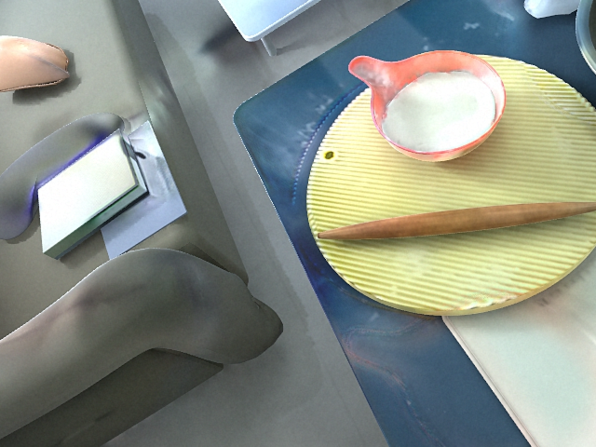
Q: What's the distance from my viewpoint to the white box seen at (84,199) (centimeters)?
A: 126.4 cm
Q: i need the depth for the brown wooden rolling pin seen at (522,213)
Report lengths in centimeters.
A: 51.3 cm
Q: The peach cushion seen at (20,60) is less than 90 cm from camera, true? True or false?
A: false
Q: Estimate depth: pixel (204,272). Report lengths in centimeters.
A: 113.6 cm
Q: Work out how far the pink flour bowl seen at (431,106) is from the camera's viewpoint. Report lengths in centimeters.
A: 61.3 cm
Q: distance camera pixel (269,157)
Report lengths in centimeters.
A: 75.4 cm
Q: Pick the nearer of pixel (494,149) and pixel (544,212).
A: pixel (544,212)
Q: Which object has the greater depth, pixel (285,255) or pixel (570,91)?
A: pixel (285,255)
